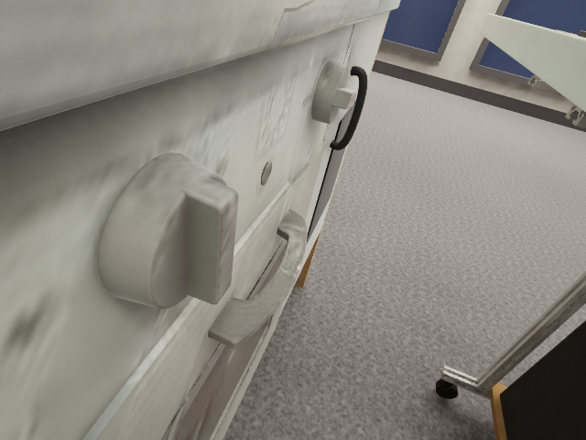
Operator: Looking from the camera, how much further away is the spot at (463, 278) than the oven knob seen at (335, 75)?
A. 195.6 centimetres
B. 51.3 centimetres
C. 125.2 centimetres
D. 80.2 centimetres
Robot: D. 80.2 centimetres
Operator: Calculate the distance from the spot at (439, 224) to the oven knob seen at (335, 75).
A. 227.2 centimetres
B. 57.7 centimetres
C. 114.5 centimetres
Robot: C. 114.5 centimetres
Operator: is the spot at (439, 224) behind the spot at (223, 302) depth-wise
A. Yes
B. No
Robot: A. Yes
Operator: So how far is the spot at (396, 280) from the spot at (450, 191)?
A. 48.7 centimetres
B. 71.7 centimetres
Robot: B. 71.7 centimetres
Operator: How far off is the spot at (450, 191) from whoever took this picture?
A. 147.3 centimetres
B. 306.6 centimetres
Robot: A. 147.3 centimetres
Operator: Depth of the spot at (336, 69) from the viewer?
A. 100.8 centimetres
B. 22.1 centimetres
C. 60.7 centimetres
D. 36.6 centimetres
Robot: B. 22.1 centimetres
